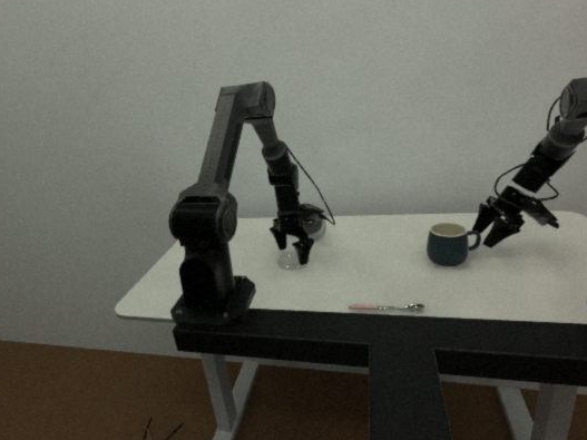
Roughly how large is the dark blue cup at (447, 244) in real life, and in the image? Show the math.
Actual span ≈ 11.8 cm
Edges: (427, 240), (473, 249)
Apparent span = √((473 - 427)² + (249 - 240)²) = 47 px
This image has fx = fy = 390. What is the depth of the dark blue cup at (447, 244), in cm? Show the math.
Distance = focal length · actual span / apparent span = 390 · 11.8 / 47 = 97.9 cm
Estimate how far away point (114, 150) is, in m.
1.562
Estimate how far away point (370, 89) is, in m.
1.212
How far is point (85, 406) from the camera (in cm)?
173.3
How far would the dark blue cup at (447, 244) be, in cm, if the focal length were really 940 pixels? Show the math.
Distance = focal length · actual span / apparent span = 940 · 11.8 / 47 = 236.0 cm
